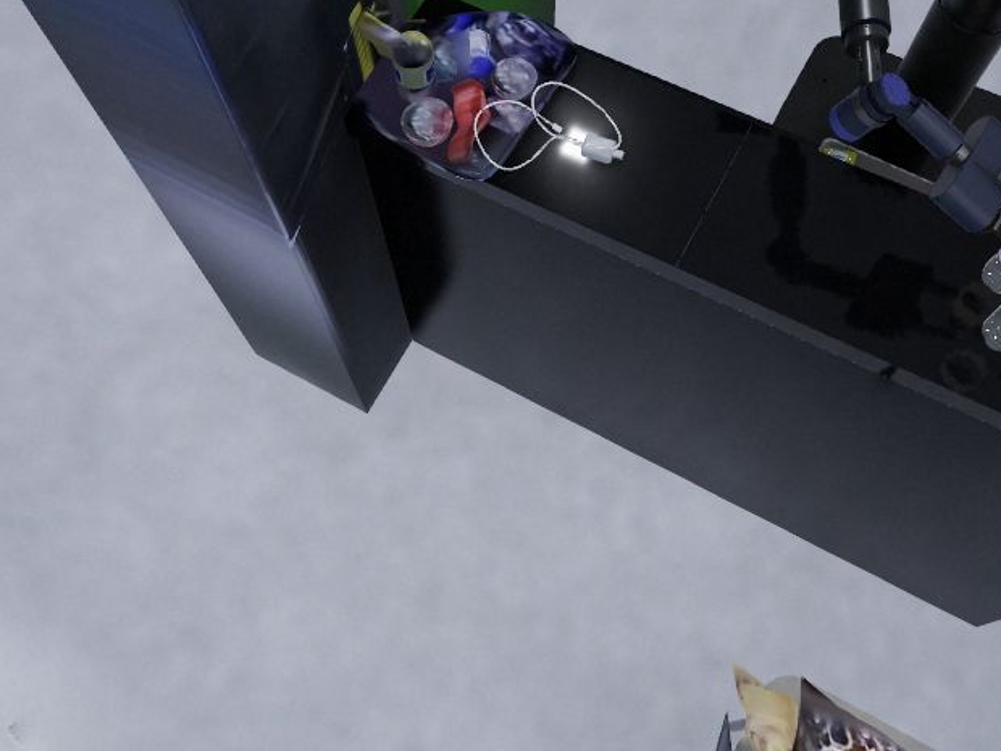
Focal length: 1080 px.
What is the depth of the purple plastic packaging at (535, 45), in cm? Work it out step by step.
Actual size ≈ 14.1 cm
Edge pixels: (496, 22), (562, 61)
Size in pixels = √((562 − 496)² + (61 − 22)²) = 77 px
Distance from the camera = focal length × actual size ÷ size in pixels = 1080 × 14.1 ÷ 77 = 197.8 cm
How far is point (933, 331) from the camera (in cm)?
170.9
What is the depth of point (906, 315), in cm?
172.2
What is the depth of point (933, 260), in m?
1.755
